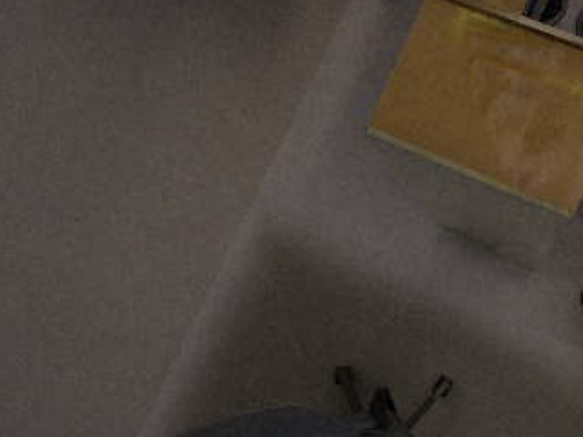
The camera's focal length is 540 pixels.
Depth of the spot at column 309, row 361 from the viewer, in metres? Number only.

1.97

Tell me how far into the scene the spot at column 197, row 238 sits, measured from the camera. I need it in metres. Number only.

2.23

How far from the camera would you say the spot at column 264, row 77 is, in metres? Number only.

2.23

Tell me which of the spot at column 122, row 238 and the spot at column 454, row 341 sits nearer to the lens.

spot at column 454, row 341

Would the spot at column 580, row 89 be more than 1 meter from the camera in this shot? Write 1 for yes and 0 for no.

0

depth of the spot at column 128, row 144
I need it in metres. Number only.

2.41

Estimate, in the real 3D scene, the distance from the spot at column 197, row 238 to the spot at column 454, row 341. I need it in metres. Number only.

1.06

